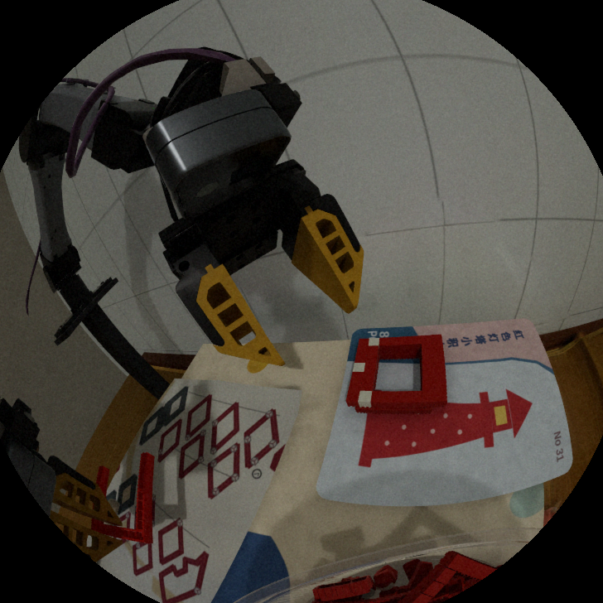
estimated depth of point (173, 388) (cm) = 23
greater camera distance (point (94, 296), point (217, 460)) = point (94, 296)
depth at point (231, 187) (cm) = 8
camera range to point (203, 385) (cm) = 22
farther one between point (252, 158) and point (243, 190) = point (243, 190)
